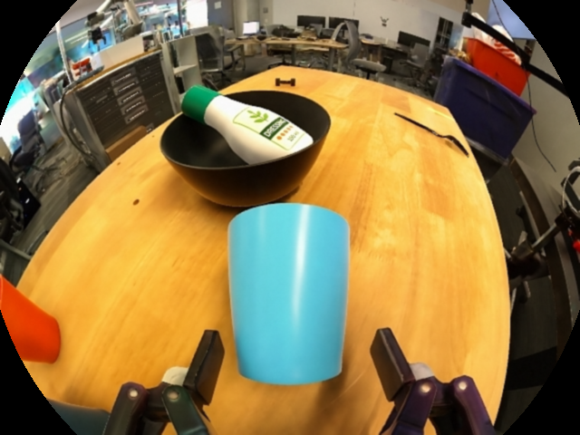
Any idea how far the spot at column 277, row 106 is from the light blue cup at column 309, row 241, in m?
0.218 m
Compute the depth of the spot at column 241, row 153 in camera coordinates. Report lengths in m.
0.182 m
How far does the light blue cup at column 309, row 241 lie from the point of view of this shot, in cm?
9.4 cm
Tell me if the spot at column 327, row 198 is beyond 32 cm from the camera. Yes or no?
no
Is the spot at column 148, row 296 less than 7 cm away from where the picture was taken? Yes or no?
no
